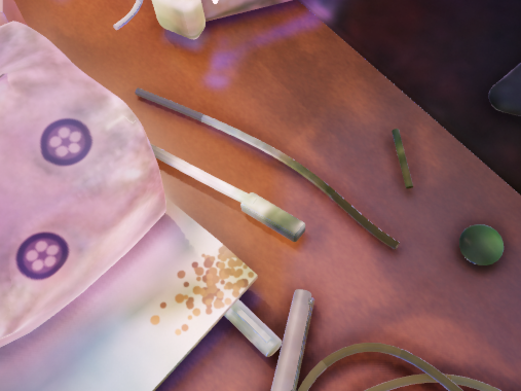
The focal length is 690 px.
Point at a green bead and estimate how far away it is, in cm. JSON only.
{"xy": [485, 240], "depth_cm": 33.5}
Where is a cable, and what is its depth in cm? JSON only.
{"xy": [414, 361], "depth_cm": 30.2}
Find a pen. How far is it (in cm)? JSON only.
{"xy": [299, 319], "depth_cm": 31.4}
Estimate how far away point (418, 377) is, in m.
0.300
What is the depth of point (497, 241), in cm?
33.6
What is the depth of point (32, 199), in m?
0.272
